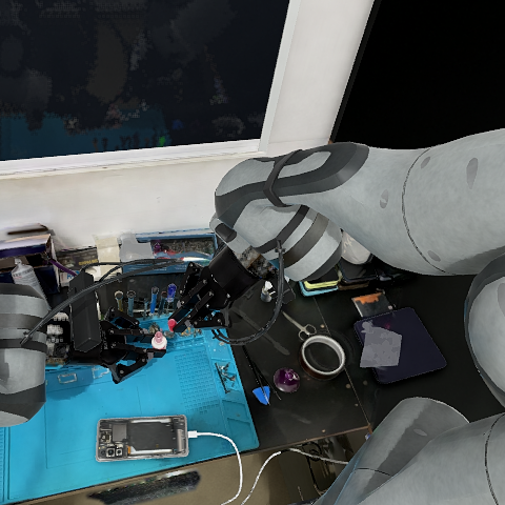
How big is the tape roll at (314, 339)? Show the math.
Physical size ≈ 8.9 cm
Edges: (305, 340), (338, 373)
Size in the image = √((338 − 305)² + (373 − 340)²) = 47 px
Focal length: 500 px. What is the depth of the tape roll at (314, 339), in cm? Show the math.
Depth = focal length × physical size ÷ size in the image = 500 × 8.9 ÷ 47 = 94.7 cm
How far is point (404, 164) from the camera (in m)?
0.41
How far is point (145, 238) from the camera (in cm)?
112.5
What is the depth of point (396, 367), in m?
0.99
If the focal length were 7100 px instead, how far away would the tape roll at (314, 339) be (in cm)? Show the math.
Depth = focal length × physical size ÷ size in the image = 7100 × 8.9 ÷ 47 = 1344.5 cm
